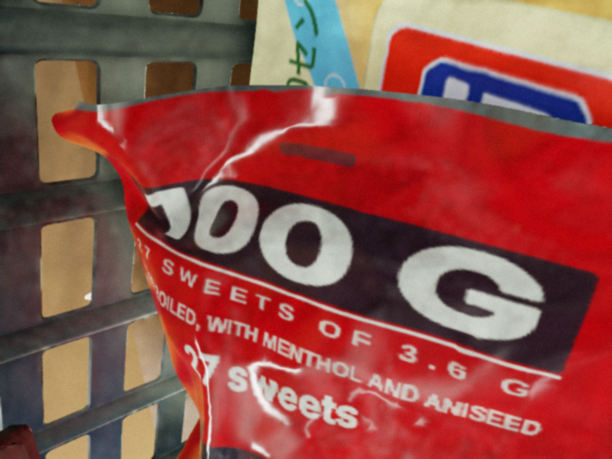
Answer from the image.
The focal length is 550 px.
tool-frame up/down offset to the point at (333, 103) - up: 5.7 cm
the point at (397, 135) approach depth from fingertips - 0.7 cm
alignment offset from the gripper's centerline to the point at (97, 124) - left: 3.7 cm, up: 5.2 cm
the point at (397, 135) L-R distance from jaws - right: 1.0 cm
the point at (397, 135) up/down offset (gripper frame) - up: 5.3 cm
